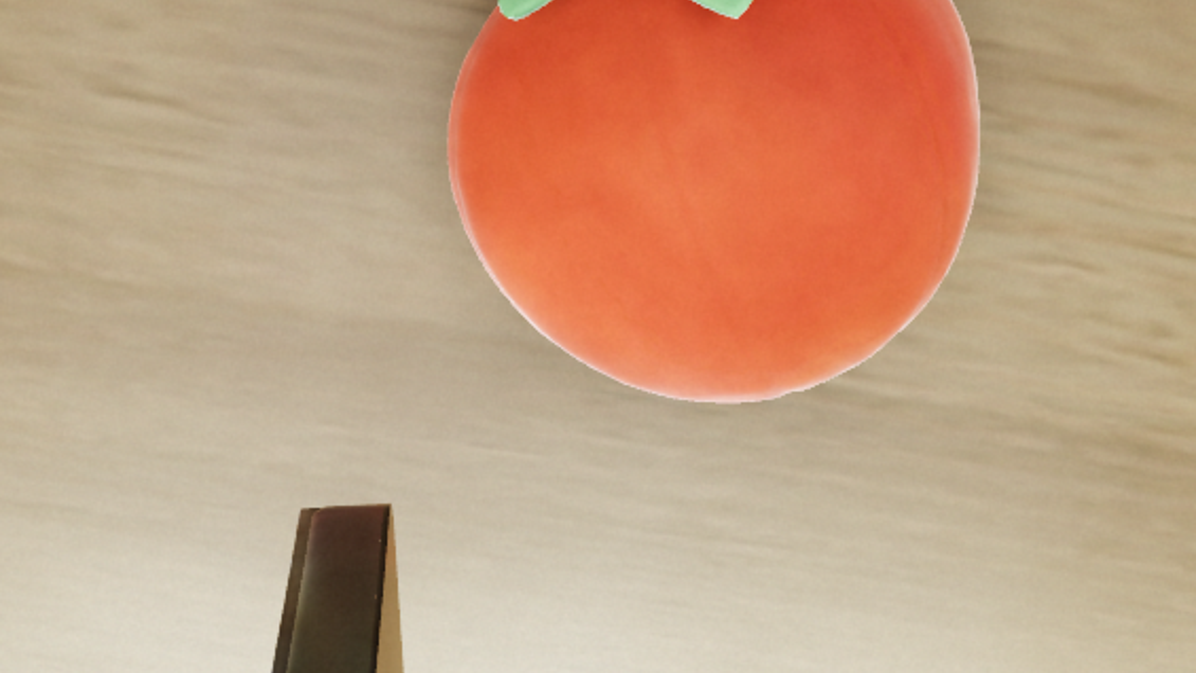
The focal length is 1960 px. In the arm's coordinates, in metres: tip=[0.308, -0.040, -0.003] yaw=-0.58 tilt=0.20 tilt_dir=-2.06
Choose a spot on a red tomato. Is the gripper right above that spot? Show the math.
Red tomato: at (646, 191)
Where the gripper would land: (825, 361)
Offset right in the image ≈ -0.017 m
Offset up in the image ≈ 0.021 m
Image right, in the arm's axes = (cos(yaw), sin(yaw)) = (cos(-0.58), sin(-0.58)) = (0.836, -0.548)
Image up, in the arm's axes = (-sin(yaw), cos(yaw)) = (0.548, 0.836)
Move = offset right * image right + offset up * image up = -0.017 * (0.836, -0.548) + 0.021 * (0.548, 0.836) = (-0.003, 0.027) m
New position = tip + move = (0.308, -0.040) + (-0.003, 0.027) = (0.305, -0.013) m
Distance to move = sqrt((-0.003)^2 + 0.027^2) = 0.027 m
Lined up (within 0.02 m)? 0.027 >= 0.02, so no
